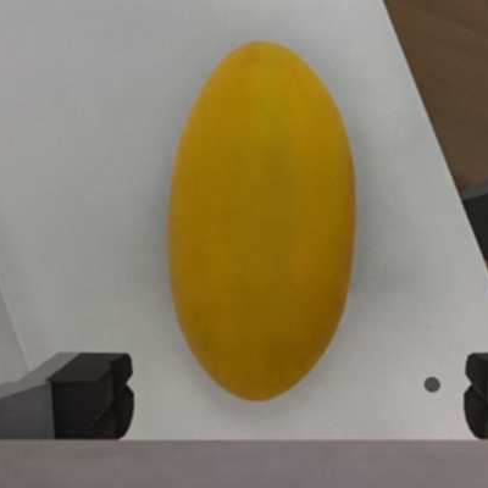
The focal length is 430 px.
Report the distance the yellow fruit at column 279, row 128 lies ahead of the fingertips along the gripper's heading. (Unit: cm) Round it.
approx. 3 cm
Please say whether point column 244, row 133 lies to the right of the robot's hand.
no
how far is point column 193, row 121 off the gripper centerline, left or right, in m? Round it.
0.03 m to the left
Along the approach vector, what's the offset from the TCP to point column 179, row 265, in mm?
approx. 28 mm
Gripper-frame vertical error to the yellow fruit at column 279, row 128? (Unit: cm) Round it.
6 cm up
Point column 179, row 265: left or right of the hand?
left
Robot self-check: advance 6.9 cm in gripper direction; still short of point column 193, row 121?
no
